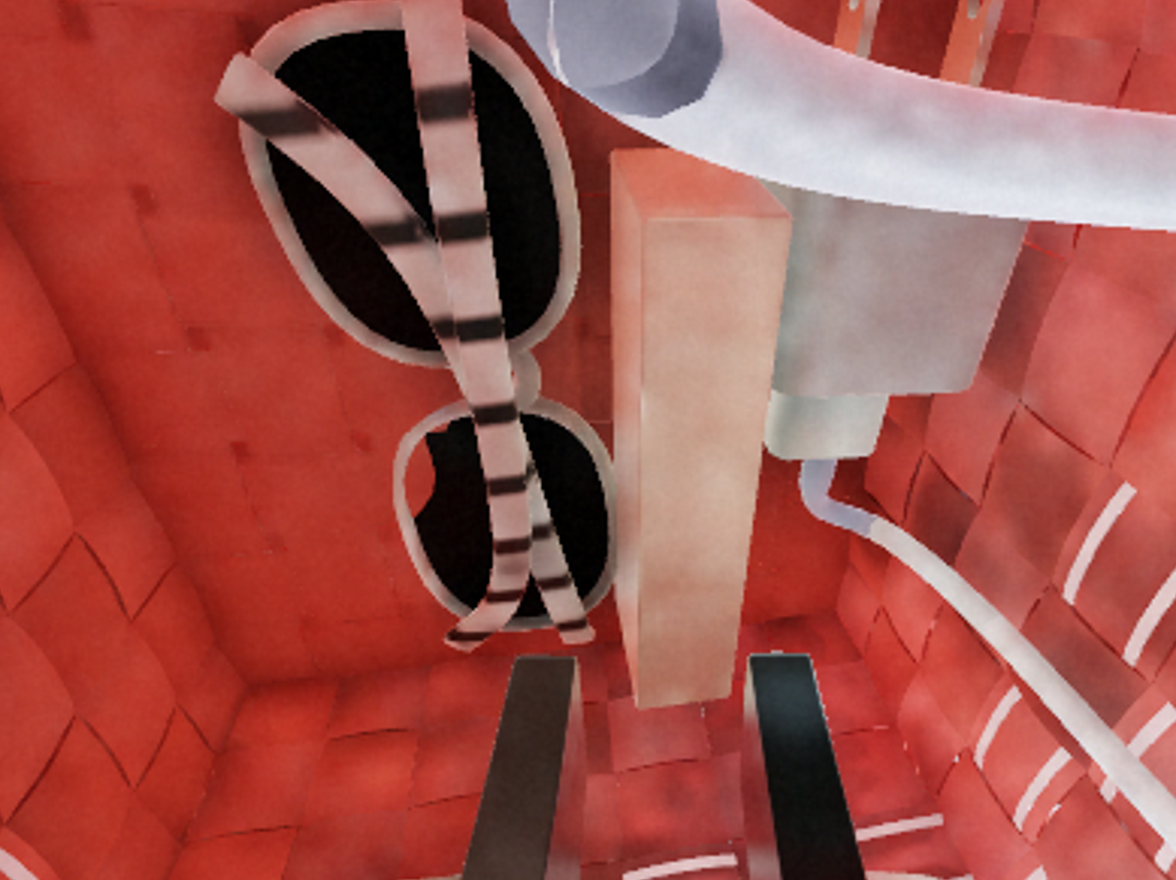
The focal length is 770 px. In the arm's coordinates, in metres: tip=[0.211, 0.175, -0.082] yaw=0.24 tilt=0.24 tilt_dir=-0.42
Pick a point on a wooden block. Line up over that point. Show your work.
Wooden block: pixel (696, 400)
Spot straight below the gripper: (645, 629)
Error right in the image ≈ 0.006 m
Error up in the image ≈ 0.037 m
Image right, in the arm's axes = (cos(yaw), sin(yaw)) = (cos(0.24), sin(0.24)) = (0.971, 0.238)
Image up, in the arm's axes = (-sin(yaw), cos(yaw)) = (-0.238, 0.971)
Move = error right × image right + error up × image up = 0.006 × (0.971, 0.238) + 0.037 × (-0.238, 0.971) = (-0.003, 0.037) m
Goal = tip + move = (0.211, 0.175) + (-0.003, 0.037) = (0.208, 0.212) m
Distance to move = √((-0.003)² + 0.037²) = 0.037 m
Lined up before the move (within 0.02 m)? 0.037 ≥ 0.02, so no
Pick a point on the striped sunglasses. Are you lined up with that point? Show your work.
Striped sunglasses: pixel (397, 243)
Spot straight below the gripper: (645, 629)
Error right in the image ≈ -0.023 m
Error up in the image ≈ 0.052 m
Image right, in the arm's axes = (cos(yaw), sin(yaw)) = (cos(0.24), sin(0.24)) = (0.971, 0.238)
Image up, in the arm's axes = (-sin(yaw), cos(yaw)) = (-0.238, 0.971)
Move = error right × image right + error up × image up = -0.023 × (0.971, 0.238) + 0.052 × (-0.238, 0.971) = (-0.035, 0.045) m
Goal = tip + move = (0.211, 0.175) + (-0.035, 0.045) = (0.176, 0.220) m
Distance to move = √((-0.035)² + 0.045²) = 0.057 m
Lined up (within 0.02 m)? 0.057 ≥ 0.02, so no
